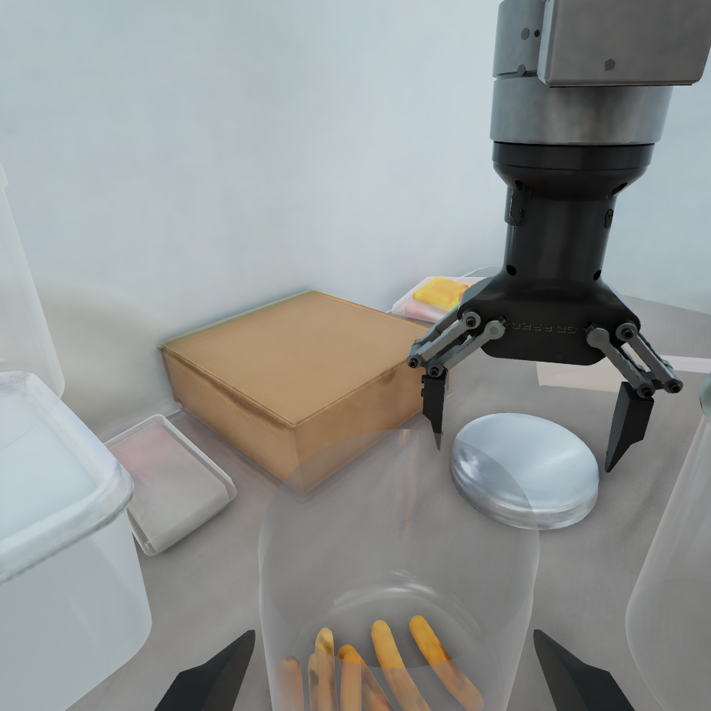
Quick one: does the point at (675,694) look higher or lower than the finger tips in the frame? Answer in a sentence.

The point at (675,694) is lower in the frame.

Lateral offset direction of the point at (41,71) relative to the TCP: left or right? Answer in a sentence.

It's left for the point at (41,71).

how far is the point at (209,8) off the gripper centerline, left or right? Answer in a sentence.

It's 12.4 cm left.

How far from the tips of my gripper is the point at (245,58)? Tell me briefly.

Around 37.1 cm to the point at (245,58).

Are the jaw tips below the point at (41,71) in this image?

Yes.

